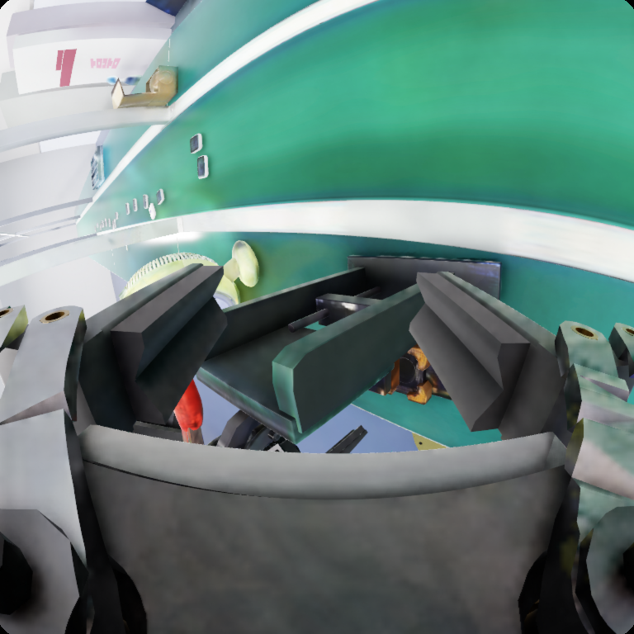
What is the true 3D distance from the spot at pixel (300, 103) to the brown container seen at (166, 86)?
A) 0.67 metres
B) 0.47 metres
B

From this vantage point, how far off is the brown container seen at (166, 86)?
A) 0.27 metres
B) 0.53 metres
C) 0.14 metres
B

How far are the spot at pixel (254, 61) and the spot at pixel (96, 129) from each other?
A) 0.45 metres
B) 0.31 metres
A

